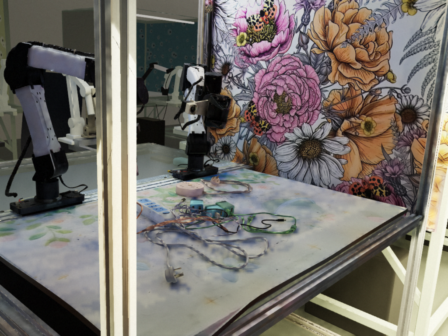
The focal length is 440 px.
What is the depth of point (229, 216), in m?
1.290
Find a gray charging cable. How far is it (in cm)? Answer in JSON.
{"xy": [187, 208], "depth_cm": 125.7}
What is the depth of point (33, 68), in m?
1.223
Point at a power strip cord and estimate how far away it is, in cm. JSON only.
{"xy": [164, 244], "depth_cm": 103.5}
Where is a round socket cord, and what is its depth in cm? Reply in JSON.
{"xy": [234, 192], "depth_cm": 149.4}
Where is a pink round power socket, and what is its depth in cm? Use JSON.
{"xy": [192, 187], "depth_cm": 146.9}
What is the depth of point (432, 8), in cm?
137.8
